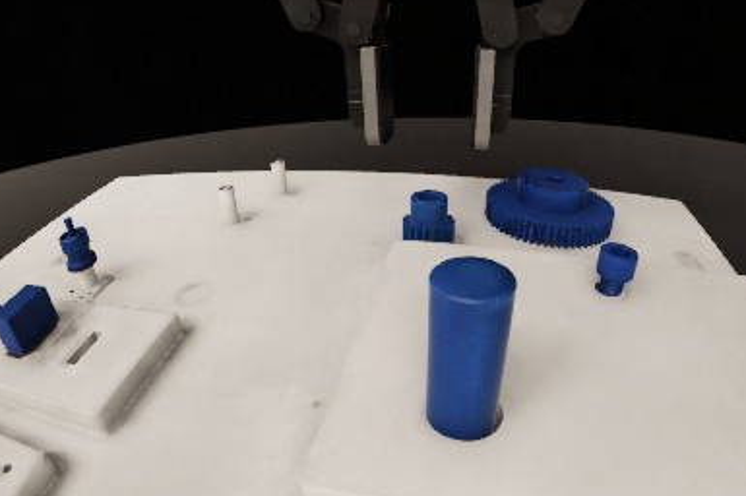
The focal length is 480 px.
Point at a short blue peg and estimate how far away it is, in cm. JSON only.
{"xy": [473, 330], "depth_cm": 8.2}
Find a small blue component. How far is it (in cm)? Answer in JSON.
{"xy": [84, 256], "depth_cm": 16.8}
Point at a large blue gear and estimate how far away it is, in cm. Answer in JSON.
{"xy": [539, 208], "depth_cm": 20.5}
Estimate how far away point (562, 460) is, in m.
0.094
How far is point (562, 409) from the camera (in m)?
0.105
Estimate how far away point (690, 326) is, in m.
0.130
